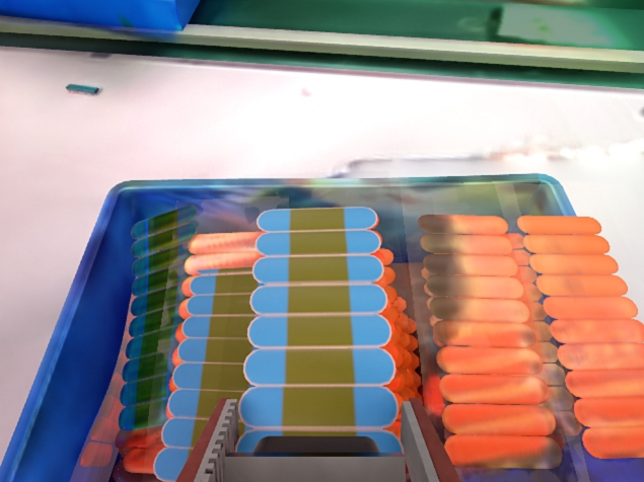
how far away is the point at x=502, y=71 from the camera in this shot -> About 66.1 cm.
From the point at x=385, y=23, how far is the point at x=304, y=20? -> About 16.1 cm.
Report the point-to-point distance between the point at x=557, y=1 and the point at x=350, y=419. -> About 95.7 cm.
